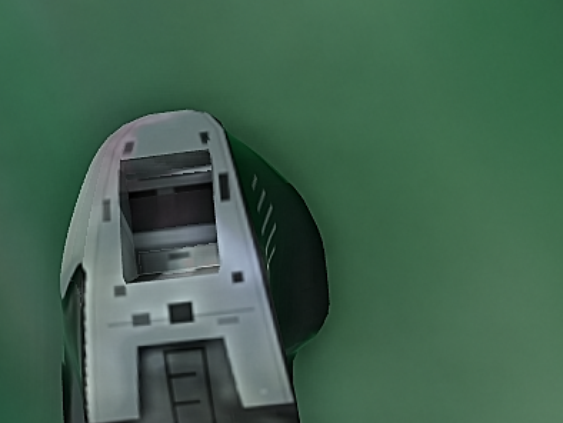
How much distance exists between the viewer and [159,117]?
0.21 m

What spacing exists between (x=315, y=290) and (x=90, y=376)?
0.07 meters

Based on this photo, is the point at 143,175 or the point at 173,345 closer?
the point at 173,345

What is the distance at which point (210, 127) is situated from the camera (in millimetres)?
208

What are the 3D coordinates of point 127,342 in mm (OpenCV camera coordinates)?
(-36, 31, 188)

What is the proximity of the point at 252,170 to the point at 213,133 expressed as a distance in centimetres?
1.4

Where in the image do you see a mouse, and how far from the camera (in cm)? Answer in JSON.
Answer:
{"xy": [146, 349], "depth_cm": 18.8}

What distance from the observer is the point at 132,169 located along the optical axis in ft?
0.68

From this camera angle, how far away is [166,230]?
20.8cm

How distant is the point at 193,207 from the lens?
8.21 inches

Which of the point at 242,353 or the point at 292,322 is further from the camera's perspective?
the point at 292,322

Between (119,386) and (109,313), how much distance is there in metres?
0.02

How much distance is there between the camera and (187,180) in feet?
0.68

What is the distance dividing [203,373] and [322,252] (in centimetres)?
5.7

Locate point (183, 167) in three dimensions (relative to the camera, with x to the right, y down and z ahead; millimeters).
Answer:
(-26, -11, 208)

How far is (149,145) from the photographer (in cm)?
20.6

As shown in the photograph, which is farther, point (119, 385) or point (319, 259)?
point (319, 259)

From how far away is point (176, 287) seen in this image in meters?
0.19
